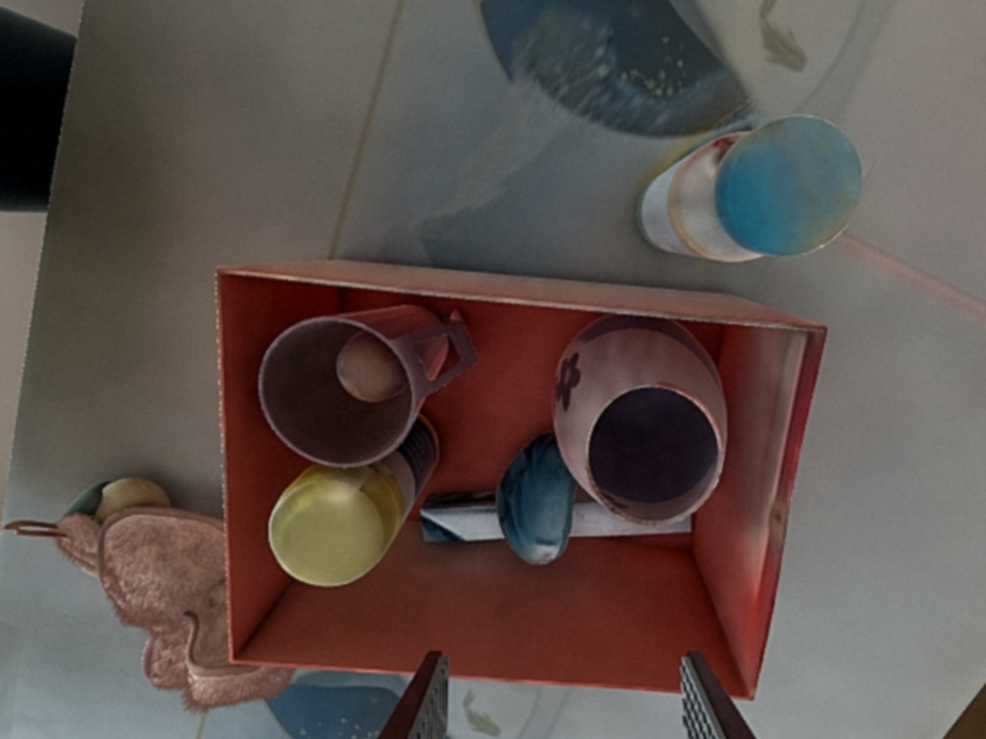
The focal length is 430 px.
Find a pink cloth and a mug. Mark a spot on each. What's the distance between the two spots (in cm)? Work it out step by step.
Pink cloth: pixel (162, 574), depth: about 29.1 cm
Mug: pixel (302, 349), depth: about 22.5 cm
Gap in the image plane: about 20.7 cm
Depth gap = 29.1 - 22.5 = 6.6 cm
Straight-line distance = sqrt(gap in the image plane^2 + depth gap^2) = sqrt(20.7^2 + 6.6^2) = 21.7 cm
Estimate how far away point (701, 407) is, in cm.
20.5
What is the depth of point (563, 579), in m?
0.291
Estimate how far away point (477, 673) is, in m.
0.230
